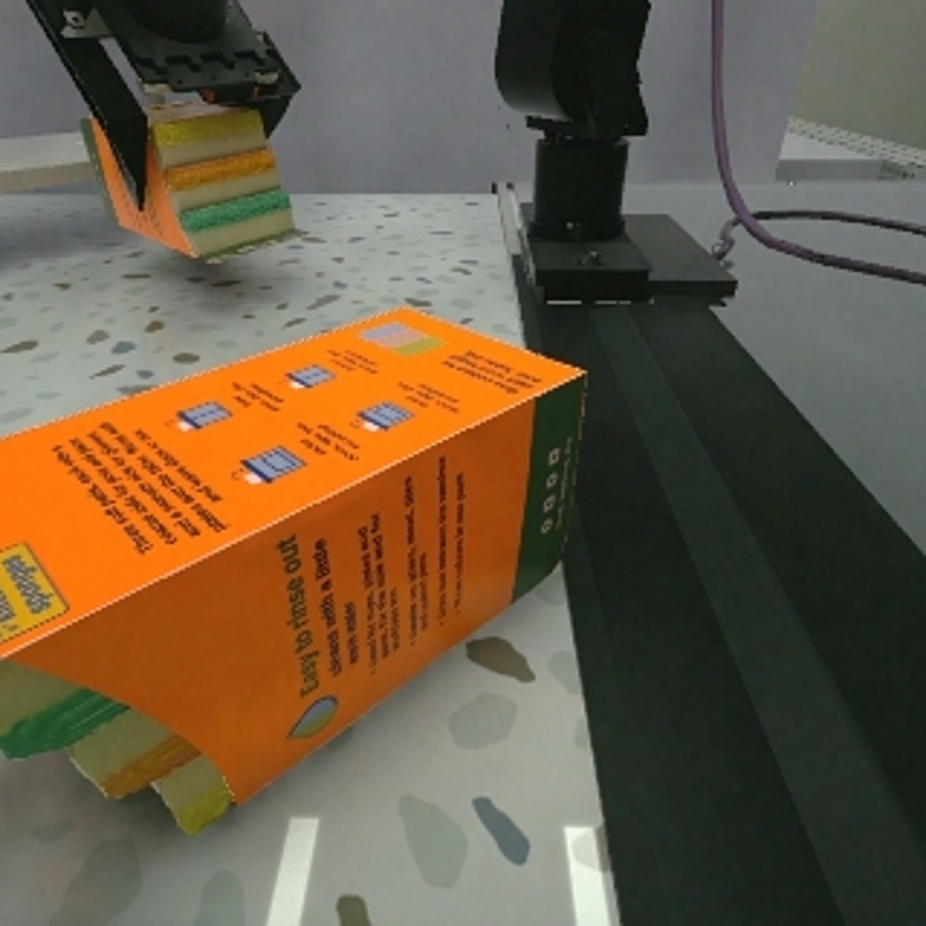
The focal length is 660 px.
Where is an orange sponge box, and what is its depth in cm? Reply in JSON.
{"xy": [218, 539], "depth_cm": 11.6}
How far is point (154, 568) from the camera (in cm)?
11.0
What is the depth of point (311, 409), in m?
0.157
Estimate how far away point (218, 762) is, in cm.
13.2
